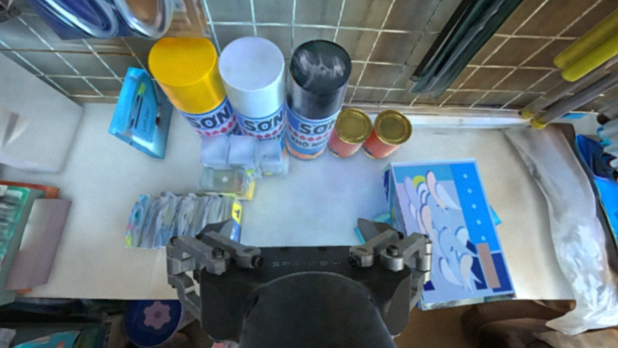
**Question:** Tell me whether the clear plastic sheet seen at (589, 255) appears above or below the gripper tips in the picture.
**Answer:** Below

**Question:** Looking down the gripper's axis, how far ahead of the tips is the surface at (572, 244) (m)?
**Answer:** 0.120 metres

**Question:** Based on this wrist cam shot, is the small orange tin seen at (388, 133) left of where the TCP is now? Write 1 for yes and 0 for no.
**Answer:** 0

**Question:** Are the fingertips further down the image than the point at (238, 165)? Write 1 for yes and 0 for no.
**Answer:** 1

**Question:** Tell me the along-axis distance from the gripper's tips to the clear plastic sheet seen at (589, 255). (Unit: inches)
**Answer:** 4.0 inches

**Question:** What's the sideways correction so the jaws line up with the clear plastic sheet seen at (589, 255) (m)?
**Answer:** Right: 0.405 metres

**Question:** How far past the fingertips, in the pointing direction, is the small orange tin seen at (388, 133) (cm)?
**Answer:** 15.1 centimetres

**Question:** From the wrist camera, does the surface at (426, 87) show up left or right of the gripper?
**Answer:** Right

